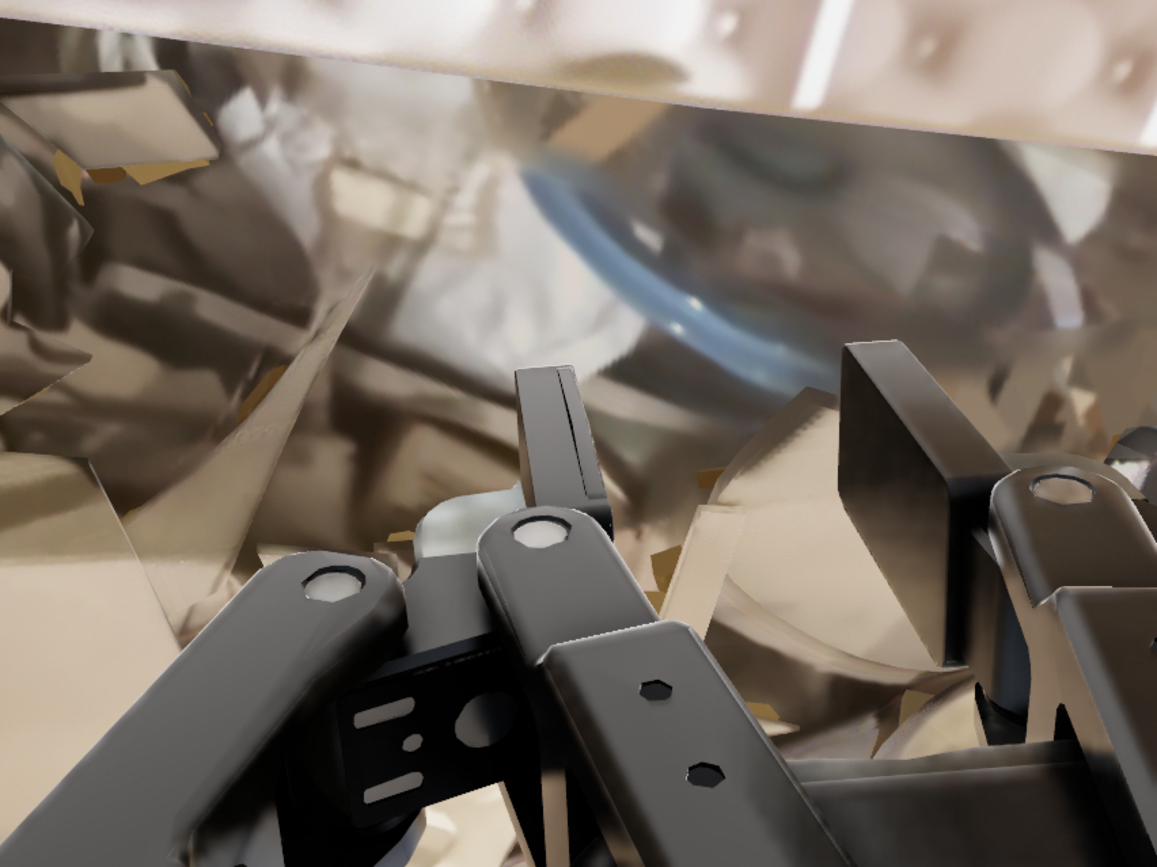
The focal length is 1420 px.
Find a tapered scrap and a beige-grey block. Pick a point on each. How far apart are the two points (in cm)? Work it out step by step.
Tapered scrap: pixel (219, 518), depth ≈ 84.0 cm
Beige-grey block: pixel (110, 136), depth ≈ 88.2 cm
Gap in the image plane ≈ 24.5 cm
Depth gap = 88.2 − 84.0 = 4.2 cm
Straight-line distance = √(gap in the image plane² + depth gap²) = √(24.5² + 4.2²) = 24.9 cm
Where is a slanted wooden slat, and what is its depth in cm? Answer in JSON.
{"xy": [709, 555], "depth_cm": 86.5}
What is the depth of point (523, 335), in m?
0.974
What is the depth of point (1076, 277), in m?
0.997
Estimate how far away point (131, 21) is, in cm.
36.3
